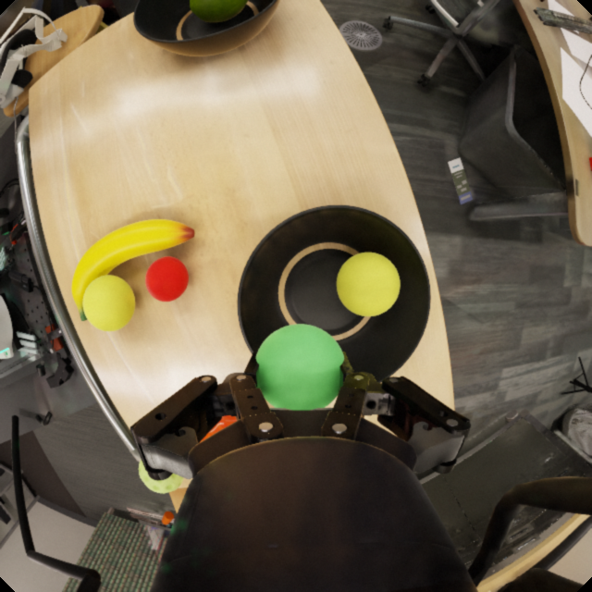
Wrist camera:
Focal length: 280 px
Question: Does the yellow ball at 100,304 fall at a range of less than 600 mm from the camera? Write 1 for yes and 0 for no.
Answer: 1

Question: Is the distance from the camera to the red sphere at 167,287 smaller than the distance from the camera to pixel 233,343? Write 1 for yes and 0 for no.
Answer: 1

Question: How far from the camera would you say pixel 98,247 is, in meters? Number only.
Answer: 0.242

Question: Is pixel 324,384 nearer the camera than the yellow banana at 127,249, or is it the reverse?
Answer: pixel 324,384

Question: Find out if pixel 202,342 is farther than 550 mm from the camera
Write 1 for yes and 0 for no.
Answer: 0

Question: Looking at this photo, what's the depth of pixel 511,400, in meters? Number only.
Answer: 1.356

